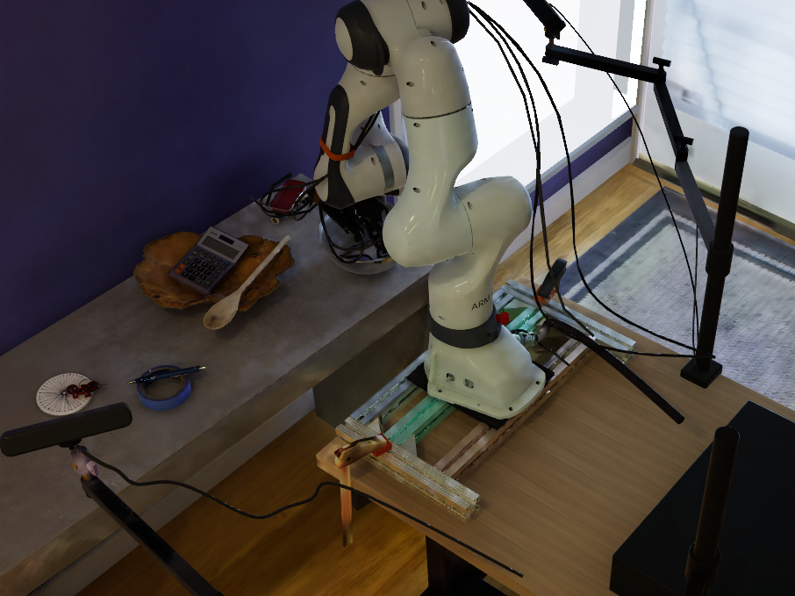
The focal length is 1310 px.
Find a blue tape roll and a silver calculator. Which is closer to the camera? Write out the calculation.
Blue tape roll: at (141, 386), depth ≈ 241.3 cm
Silver calculator: at (210, 252), depth ≈ 266.1 cm
Compare the depths: 241.3 < 266.1
Closer to the camera: blue tape roll
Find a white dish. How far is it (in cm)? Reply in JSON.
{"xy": [49, 398], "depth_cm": 242.0}
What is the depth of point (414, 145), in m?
2.054
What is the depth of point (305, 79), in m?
2.842
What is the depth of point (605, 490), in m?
2.213
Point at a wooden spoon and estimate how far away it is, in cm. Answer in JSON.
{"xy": [213, 318], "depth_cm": 249.7}
